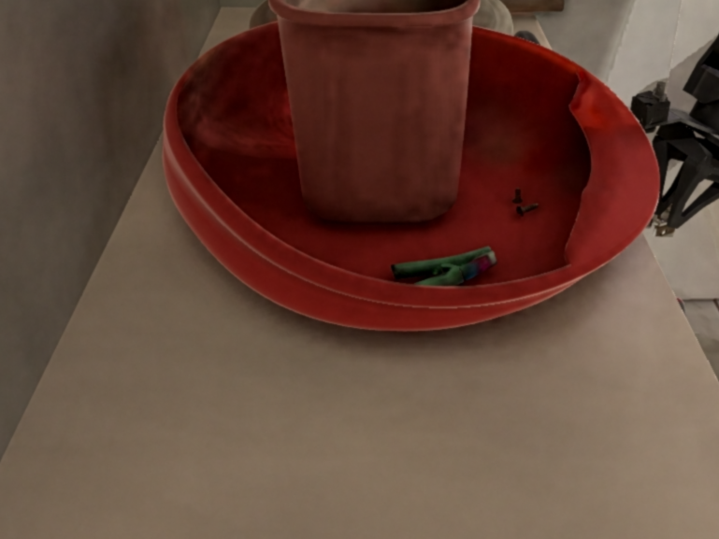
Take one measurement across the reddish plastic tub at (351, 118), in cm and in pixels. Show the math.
Actual span: about 11.4 cm
Edge pixels: (287, 85), (467, 85)
Span in pixels = 467 - 287 = 180 px
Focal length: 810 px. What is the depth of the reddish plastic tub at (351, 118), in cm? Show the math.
Distance from the camera = focal length * actual span / span in pixels = 810 * 11.4 / 180 = 51.3 cm
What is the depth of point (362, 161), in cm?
51.1
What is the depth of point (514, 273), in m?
0.48
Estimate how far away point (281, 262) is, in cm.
43.2
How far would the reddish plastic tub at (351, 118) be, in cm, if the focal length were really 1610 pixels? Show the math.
Distance from the camera = focal length * actual span / span in pixels = 1610 * 11.4 / 180 = 102.0 cm
